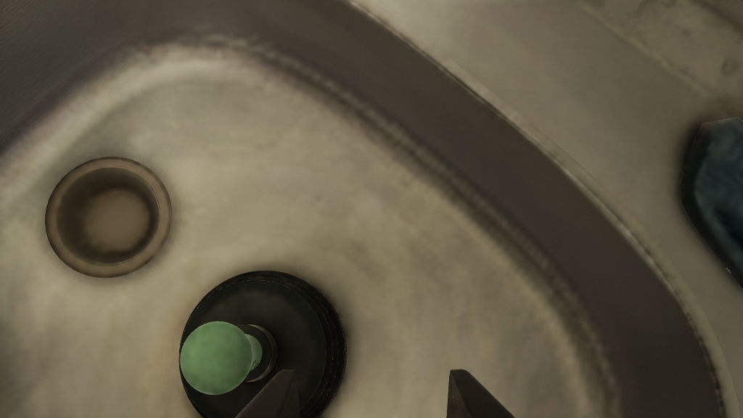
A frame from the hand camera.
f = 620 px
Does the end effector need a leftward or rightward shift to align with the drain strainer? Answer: It's left for the drain strainer.
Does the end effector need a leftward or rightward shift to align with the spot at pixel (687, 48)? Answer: It's right for the spot at pixel (687, 48).
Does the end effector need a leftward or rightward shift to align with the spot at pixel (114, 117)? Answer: It's left for the spot at pixel (114, 117).
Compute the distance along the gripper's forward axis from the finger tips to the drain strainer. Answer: Estimated 9.4 inches.
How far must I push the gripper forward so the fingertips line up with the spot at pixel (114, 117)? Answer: About 11.0 inches.
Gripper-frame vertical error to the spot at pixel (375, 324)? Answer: The gripper should go 5.3 inches down.
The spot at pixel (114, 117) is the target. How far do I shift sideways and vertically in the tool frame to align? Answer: Go 6.1 inches left and 1.1 inches down.
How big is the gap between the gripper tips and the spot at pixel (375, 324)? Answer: Estimated at 9.9 inches.
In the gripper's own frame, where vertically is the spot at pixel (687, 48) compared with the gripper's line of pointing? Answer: It's 1.1 inches up.
